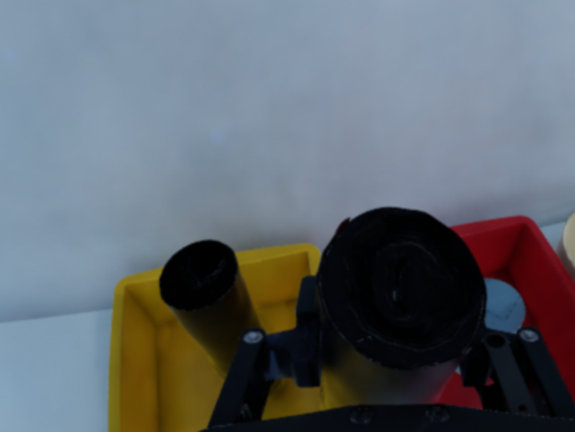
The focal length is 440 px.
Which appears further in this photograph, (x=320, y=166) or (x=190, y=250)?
(x=320, y=166)

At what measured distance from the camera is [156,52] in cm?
24.7

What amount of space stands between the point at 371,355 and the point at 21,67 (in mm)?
272

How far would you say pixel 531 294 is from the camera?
342 millimetres

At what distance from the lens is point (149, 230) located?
0.359 meters

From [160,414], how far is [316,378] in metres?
0.286

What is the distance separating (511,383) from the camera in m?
0.089

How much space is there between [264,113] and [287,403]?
0.225 m

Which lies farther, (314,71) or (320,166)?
(320,166)

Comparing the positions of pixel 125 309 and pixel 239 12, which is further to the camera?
pixel 125 309

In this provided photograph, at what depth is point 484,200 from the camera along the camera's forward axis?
14.84 inches

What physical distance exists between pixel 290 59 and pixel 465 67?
0.398 ft

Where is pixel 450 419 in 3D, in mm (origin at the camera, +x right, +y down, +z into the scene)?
(32, 43, 80)

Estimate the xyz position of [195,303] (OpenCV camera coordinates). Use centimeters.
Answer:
(-4.9, 4.6, 22.6)

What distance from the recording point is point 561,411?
7.8 centimetres

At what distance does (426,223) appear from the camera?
11.7 centimetres

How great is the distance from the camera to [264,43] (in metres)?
0.251
